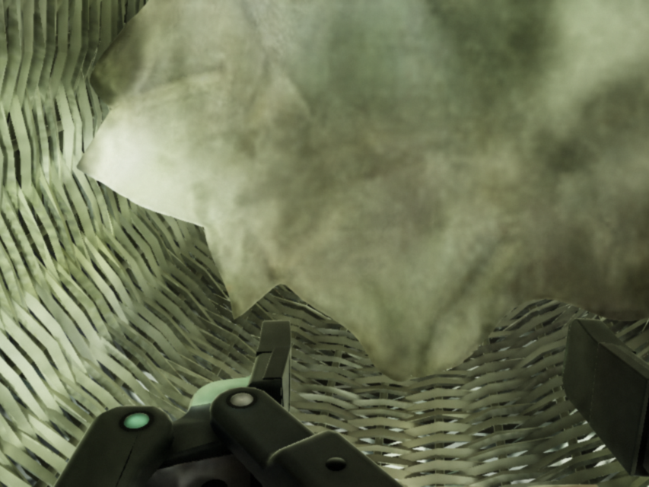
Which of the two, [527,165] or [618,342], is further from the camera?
[527,165]

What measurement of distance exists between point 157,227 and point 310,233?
3.57 inches

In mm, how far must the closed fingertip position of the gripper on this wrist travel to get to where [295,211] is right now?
65

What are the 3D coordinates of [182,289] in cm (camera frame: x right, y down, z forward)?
(-6.2, 2.0, 26.4)

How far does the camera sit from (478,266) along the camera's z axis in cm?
20.5

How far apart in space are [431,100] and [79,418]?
0.516 ft

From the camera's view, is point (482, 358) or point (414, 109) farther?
point (482, 358)

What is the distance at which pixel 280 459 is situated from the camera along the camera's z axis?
0.299 feet

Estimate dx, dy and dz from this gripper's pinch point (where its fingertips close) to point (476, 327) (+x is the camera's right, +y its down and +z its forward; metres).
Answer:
(0.023, 0.001, 0.032)

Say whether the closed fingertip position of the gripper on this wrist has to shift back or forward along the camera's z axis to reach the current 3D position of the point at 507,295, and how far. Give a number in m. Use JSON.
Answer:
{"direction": "forward", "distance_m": 0.033}

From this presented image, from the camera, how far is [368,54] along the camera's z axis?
0.179 meters

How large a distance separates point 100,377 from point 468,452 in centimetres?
14.5

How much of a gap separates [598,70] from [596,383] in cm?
9.5

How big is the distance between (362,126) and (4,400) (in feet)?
0.461

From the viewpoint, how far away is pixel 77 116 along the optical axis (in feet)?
0.701

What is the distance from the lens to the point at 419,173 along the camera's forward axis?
199mm

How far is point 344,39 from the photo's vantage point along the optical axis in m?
0.176

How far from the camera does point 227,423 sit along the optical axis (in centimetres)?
10.7

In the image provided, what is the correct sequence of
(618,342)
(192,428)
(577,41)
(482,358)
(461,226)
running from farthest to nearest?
(482,358)
(461,226)
(577,41)
(618,342)
(192,428)

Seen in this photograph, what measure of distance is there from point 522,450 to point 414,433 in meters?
0.045

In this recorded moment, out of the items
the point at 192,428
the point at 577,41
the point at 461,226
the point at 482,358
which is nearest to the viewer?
the point at 192,428

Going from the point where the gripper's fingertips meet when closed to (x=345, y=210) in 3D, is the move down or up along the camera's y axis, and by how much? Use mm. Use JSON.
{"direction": "up", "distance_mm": 38}

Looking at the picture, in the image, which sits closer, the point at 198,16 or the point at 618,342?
the point at 618,342

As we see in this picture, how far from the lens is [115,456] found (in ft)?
0.320

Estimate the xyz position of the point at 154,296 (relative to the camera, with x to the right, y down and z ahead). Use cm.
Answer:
(-7.2, 2.2, 25.4)

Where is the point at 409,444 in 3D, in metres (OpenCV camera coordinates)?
(0.035, 0.083, 0.251)

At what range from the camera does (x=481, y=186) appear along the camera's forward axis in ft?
0.649
